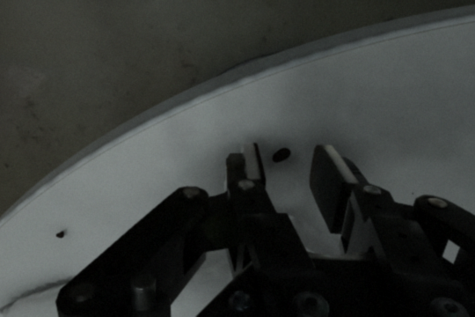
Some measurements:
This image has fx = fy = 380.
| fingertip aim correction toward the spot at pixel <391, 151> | right by 5 cm, up by 0 cm |
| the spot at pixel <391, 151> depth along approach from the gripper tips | 1 cm |
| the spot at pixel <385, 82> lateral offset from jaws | right by 4 cm |
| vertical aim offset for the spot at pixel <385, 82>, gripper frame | up by 3 cm |
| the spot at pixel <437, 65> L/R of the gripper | right |
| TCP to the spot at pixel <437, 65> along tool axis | 1 cm |
